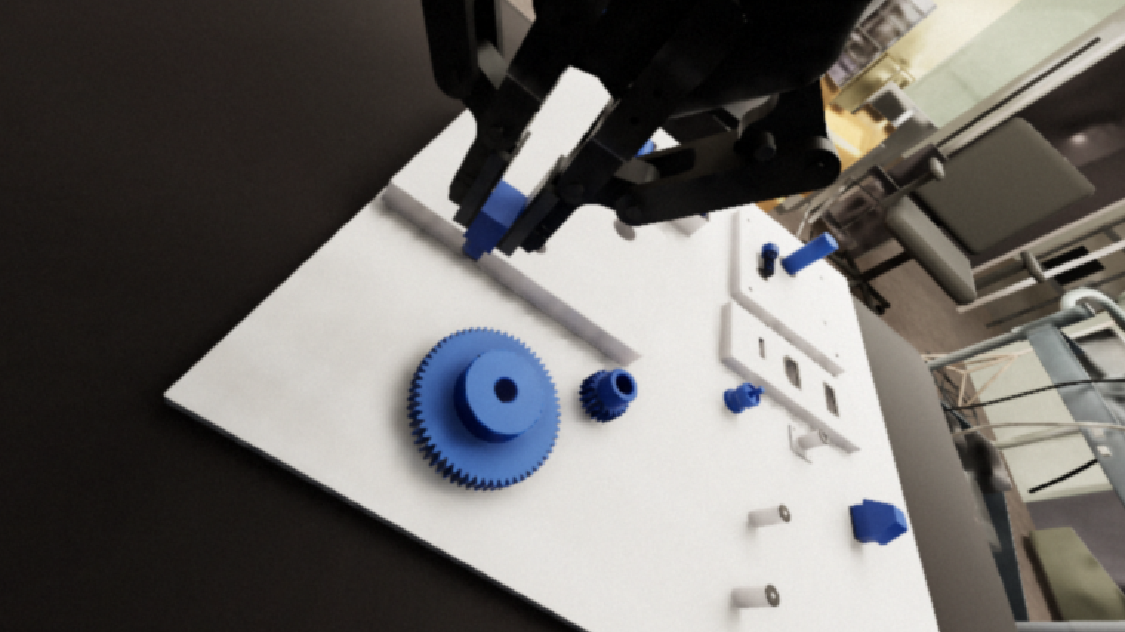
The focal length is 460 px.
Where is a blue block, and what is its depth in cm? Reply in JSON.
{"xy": [492, 230], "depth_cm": 16.3}
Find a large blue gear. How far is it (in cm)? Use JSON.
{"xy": [484, 382], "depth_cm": 17.1}
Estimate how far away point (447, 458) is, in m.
0.16
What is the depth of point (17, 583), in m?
0.11
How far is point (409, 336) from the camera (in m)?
0.19
